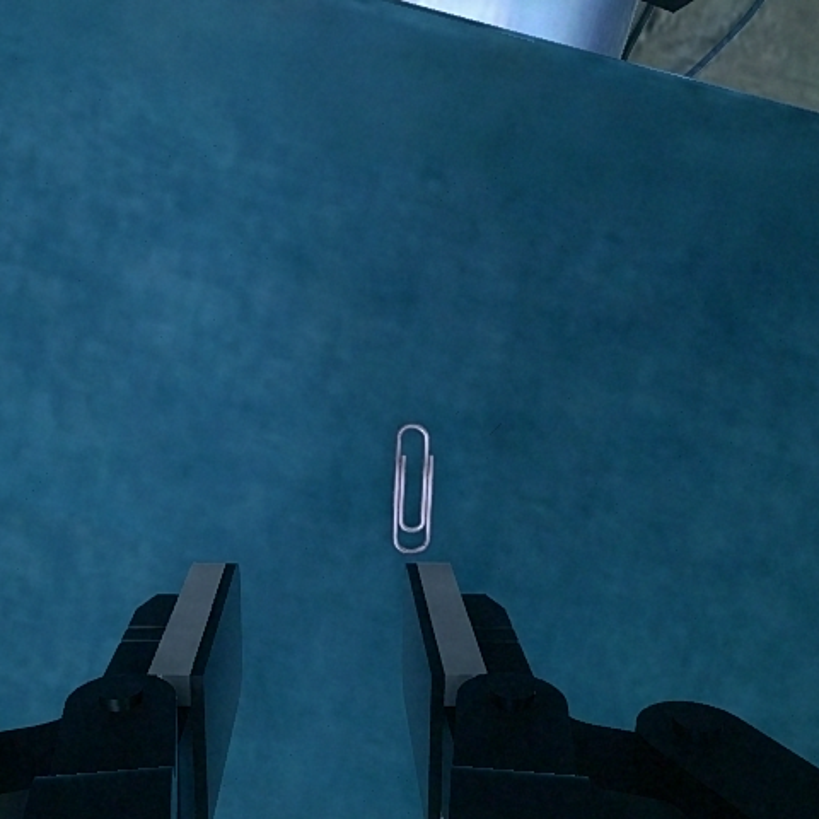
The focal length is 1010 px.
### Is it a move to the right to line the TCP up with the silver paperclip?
yes

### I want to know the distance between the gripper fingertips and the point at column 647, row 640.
around 0.099 m

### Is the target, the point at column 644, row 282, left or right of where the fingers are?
right

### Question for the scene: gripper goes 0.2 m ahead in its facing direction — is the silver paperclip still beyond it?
no

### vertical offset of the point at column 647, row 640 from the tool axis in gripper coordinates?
down 0.032 m

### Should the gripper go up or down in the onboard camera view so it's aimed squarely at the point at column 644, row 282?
up

